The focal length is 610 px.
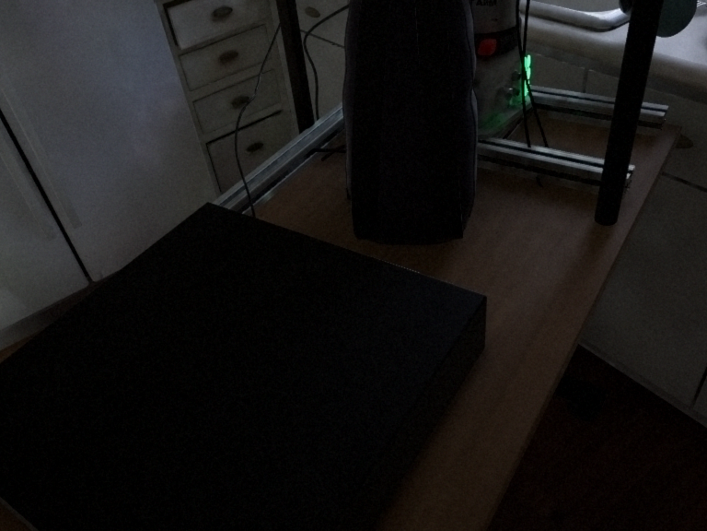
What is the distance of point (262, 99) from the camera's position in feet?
7.553

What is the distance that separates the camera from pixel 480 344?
0.711 meters

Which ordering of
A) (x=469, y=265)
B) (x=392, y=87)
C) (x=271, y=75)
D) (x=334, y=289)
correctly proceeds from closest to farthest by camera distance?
(x=334, y=289)
(x=392, y=87)
(x=469, y=265)
(x=271, y=75)

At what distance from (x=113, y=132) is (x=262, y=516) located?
161.6 centimetres

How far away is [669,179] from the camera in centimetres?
119.2

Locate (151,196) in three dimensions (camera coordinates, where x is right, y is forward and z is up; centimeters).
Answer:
(-68.0, 202.7, 23.1)

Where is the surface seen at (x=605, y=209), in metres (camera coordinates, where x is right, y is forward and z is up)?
(0.357, 0.863, 0.079)

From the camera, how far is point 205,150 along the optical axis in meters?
2.254

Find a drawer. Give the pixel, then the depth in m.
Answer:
(232,56), 2.121 m

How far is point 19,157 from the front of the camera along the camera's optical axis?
1719 millimetres

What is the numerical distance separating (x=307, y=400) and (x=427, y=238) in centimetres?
35.9

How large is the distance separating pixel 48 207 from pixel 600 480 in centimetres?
171.8

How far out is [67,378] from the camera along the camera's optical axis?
65.2 centimetres

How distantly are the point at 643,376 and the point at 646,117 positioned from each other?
2.451 ft

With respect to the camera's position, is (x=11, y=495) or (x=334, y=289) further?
(x=334, y=289)

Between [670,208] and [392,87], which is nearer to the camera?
[392,87]

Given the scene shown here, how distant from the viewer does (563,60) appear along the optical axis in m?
1.263

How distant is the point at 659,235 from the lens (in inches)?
50.10
